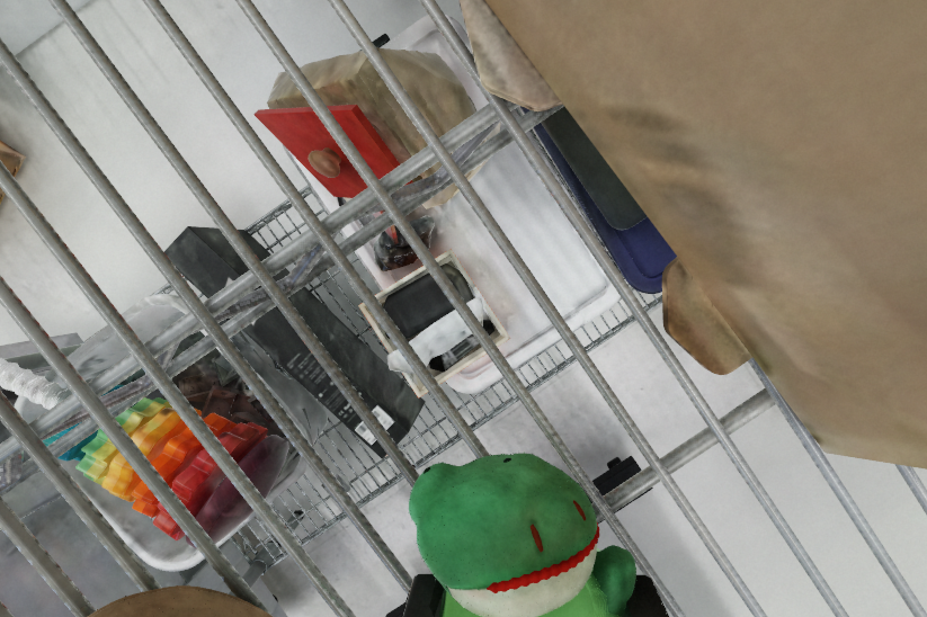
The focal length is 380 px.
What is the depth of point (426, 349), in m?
0.459
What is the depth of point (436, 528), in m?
0.072
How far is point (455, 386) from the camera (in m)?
0.521
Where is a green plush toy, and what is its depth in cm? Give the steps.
Location: (486, 535)
Edge pixels: (445, 589), (634, 584)
Apparent size = sqrt((634 - 445)^2 + (589 - 584)^2) = 189 px
Real size: about 3.6 cm
Distance from the camera = focal length * real size / apparent size = 380 * 3.6 / 189 = 7.2 cm
